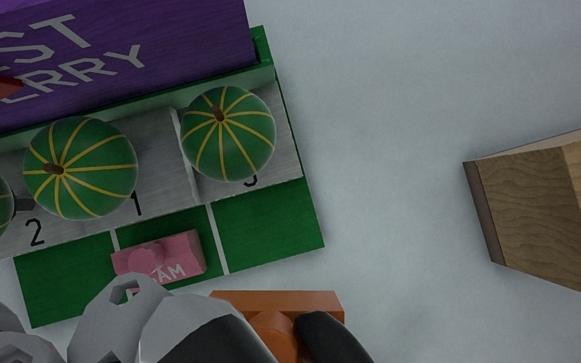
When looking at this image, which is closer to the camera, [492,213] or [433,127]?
[492,213]

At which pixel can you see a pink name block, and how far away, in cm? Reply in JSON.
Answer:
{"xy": [171, 260], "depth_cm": 22.4}

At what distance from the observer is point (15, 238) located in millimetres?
222

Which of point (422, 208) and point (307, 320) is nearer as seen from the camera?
point (307, 320)

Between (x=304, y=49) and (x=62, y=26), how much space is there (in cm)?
16.2

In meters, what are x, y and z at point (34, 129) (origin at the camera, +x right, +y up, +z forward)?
(-0.116, 0.023, 0.197)

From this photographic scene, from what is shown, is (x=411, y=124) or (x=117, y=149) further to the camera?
(x=411, y=124)

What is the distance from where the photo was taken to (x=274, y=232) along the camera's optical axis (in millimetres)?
249

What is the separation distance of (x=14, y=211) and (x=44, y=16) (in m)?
0.113

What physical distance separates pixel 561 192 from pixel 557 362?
0.143m

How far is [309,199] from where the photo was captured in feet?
0.820

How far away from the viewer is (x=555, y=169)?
175 mm

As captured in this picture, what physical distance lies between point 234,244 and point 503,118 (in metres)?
0.177

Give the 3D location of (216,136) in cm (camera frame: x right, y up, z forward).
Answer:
(-2.8, 1.7, 16.3)

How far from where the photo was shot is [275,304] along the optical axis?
12.4cm

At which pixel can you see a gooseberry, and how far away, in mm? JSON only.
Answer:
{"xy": [212, 145], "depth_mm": 164}

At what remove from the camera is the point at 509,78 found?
264mm

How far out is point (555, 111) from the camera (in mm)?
264

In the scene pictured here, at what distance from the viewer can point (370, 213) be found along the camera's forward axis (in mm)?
261
